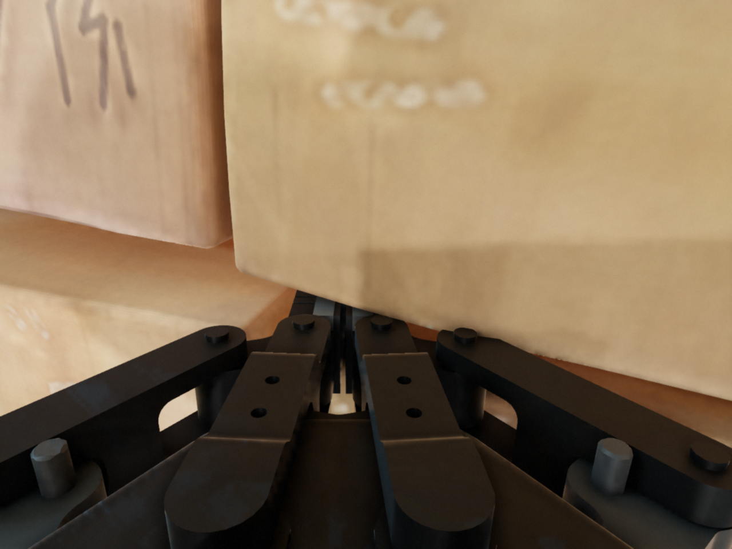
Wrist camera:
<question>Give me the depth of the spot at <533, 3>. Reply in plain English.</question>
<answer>It's about 3.3 in away.</answer>
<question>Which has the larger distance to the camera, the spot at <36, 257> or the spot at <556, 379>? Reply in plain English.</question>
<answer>The spot at <36, 257> is farther.</answer>
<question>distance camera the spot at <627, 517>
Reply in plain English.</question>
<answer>About 3.0 in.</answer>
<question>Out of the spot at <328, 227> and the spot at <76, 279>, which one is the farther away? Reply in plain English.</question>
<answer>That's the spot at <76, 279>.</answer>
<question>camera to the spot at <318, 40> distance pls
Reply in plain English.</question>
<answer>3.9 in.</answer>
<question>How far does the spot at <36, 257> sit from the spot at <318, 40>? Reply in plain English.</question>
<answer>About 6.6 in.</answer>
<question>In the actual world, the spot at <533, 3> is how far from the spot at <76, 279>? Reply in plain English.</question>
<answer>6.9 in</answer>
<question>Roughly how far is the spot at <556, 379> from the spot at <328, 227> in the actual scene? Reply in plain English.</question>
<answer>roughly 2.2 in</answer>
